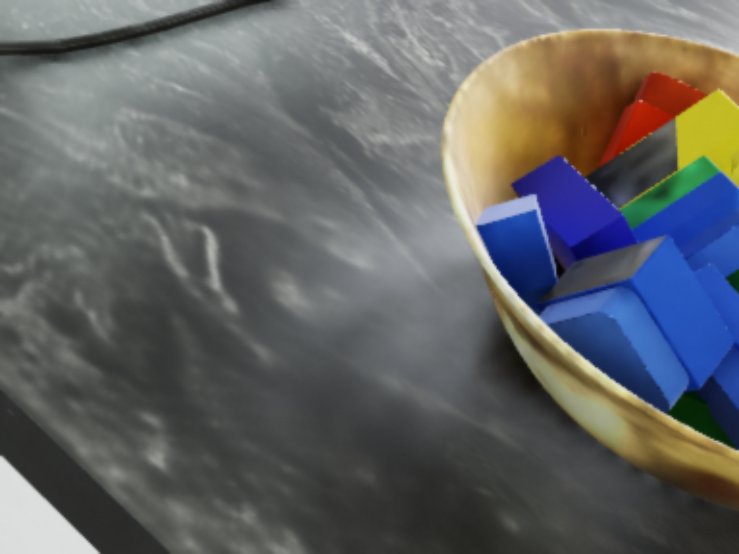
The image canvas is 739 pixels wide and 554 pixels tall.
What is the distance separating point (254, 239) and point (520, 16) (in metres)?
0.345

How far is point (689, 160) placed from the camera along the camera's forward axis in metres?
0.865

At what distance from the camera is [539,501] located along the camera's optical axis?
2.508ft

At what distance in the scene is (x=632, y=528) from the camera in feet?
2.517

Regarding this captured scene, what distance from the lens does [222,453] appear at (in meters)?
0.734

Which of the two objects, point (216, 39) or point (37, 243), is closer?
point (37, 243)

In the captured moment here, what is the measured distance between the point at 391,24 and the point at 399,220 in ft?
0.680

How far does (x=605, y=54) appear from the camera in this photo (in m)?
0.933

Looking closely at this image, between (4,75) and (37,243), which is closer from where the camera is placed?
(37,243)

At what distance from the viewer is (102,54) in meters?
0.945

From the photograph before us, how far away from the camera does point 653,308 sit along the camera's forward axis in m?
0.740

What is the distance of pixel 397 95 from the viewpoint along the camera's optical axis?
3.266 ft

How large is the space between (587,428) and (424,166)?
0.233 m

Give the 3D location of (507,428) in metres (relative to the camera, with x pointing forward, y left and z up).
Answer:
(0.796, -0.068, -0.075)

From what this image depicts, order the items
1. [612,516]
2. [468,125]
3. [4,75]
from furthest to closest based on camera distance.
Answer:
[4,75], [468,125], [612,516]

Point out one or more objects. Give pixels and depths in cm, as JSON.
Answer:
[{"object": "black cable", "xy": [70, 41], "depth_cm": 93.2}]

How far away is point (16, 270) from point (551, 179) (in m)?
0.287

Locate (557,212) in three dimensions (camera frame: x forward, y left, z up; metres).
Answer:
(0.837, -0.098, 0.034)
